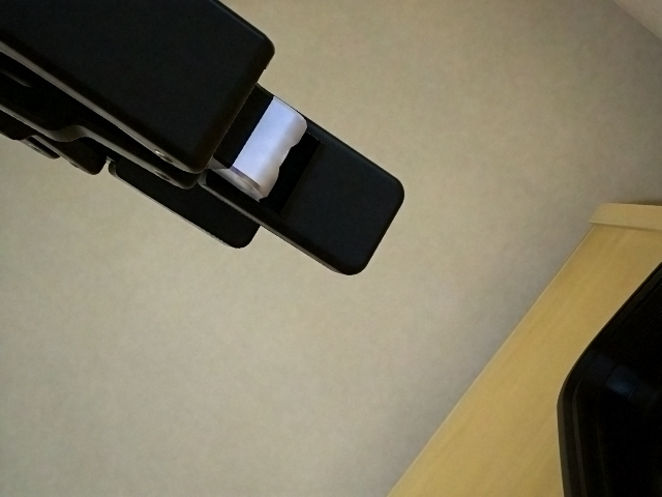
Input: Along the viewing direction, how far away is the spot at pixel (25, 417)?
Output: 1119 mm.
Input: Tell me how far into the scene the spot at pixel (636, 466) sits, measured from the camera.
Output: 729 mm.
Input: Say which is nearer to the lens: the spot at pixel (48, 466) or the spot at pixel (229, 169).
Output: The spot at pixel (229, 169).
Input: Measure the spot at pixel (25, 417) to the spot at pixel (238, 96), straight line.
Output: 877 mm.
